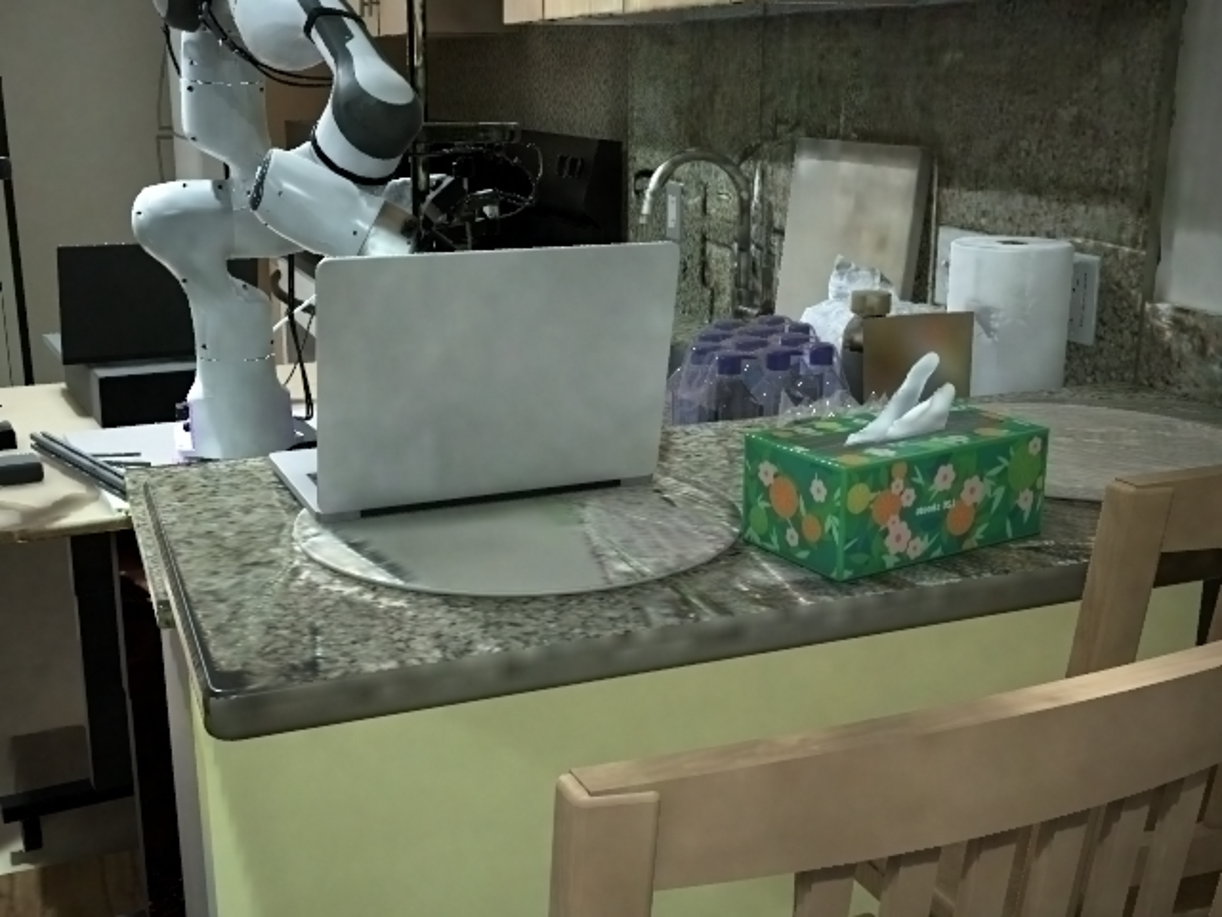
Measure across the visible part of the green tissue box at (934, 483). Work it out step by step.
Physical size ~ 25.4 cm
Edge pixels: (743, 516), (1046, 464)
Size in pixels = sqrt((1046 - 743)**2 + (516 - 464)**2) = 307 px
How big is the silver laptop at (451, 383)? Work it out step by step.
Physical size ~ 31.0 cm
Edge pixels: (317, 390), (668, 373)
Size in pixels = sqrt((668 - 317)**2 + (390 - 373)**2) = 351 px
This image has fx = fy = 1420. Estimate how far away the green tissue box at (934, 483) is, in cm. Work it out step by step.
Distance = focal length * physical size / size in pixels = 1420 * 25.4 / 307 = 117.5 cm
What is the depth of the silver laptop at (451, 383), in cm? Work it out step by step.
Distance = focal length * physical size / size in pixels = 1420 * 31.0 / 351 = 125.4 cm
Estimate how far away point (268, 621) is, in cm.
99.7
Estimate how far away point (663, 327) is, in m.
1.235
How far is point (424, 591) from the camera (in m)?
1.046
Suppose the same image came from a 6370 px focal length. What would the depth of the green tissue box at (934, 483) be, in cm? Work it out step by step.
Distance = focal length * physical size / size in pixels = 6370 * 25.4 / 307 = 527.0 cm
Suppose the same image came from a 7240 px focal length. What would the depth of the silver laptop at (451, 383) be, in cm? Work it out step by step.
Distance = focal length * physical size / size in pixels = 7240 * 31.0 / 351 = 639.4 cm
